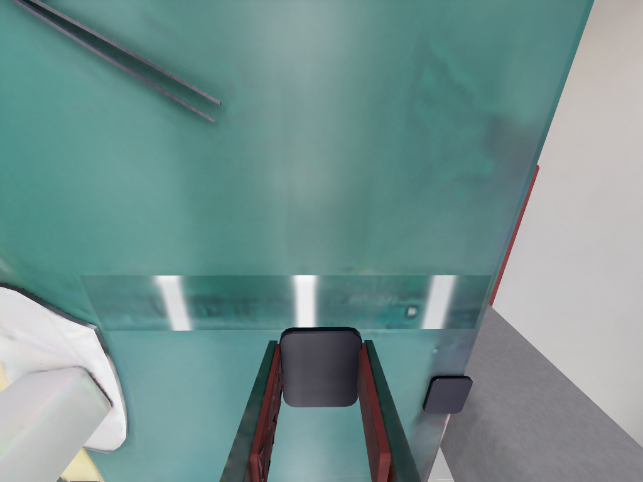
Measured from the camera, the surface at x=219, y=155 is 13 cm away.
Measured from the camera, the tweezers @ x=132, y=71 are 11 cm away.
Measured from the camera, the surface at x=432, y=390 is 20 cm away.
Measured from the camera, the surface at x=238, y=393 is 20 cm away.
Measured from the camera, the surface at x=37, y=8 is 11 cm away.
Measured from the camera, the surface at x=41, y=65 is 11 cm away.
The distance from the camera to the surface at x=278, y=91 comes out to 12 cm.
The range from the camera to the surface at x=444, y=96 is 12 cm.
